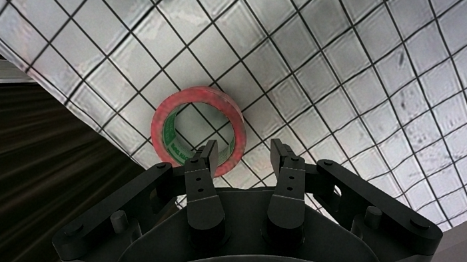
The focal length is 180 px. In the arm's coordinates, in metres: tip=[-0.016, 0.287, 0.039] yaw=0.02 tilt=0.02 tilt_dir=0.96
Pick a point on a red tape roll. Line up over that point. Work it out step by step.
Red tape roll: pixel (170, 145)
Where the gripper would land: (243, 135)
Offset right in the image ≈ -0.085 m
Offset up in the image ≈ -0.014 m
Image right, in the arm's axes = (cos(yaw), sin(yaw)) = (cos(0.02), sin(0.02)) = (1.000, 0.020)
Image up, in the arm's axes = (-sin(yaw), cos(yaw)) = (-0.020, 1.000)
Move = offset right * image right + offset up * image up = -0.085 * (1.000, 0.020) + (-0.014) * (-0.020, 1.000) = (-0.085, -0.016) m
Target = tip + move = (-0.016, 0.287) + (-0.085, -0.016) = (-0.101, 0.271) m
Length of the move = sqrt((-0.085)^2 + (-0.016)^2) = 0.086 m
Already lined up (within 0.02 m)? 0.086 >= 0.02, so no
